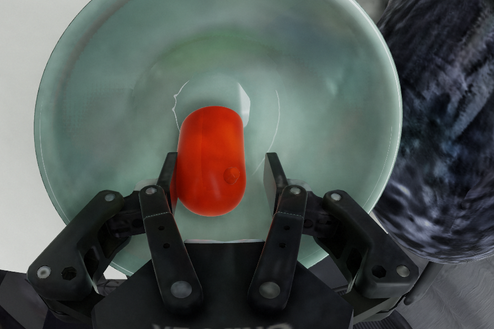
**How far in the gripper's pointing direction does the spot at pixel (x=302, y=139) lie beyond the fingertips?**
1.2 cm

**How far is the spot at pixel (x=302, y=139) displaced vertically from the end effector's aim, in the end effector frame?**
1.1 cm up

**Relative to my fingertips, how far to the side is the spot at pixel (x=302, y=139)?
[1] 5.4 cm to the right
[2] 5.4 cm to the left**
[1] 5.4 cm to the right

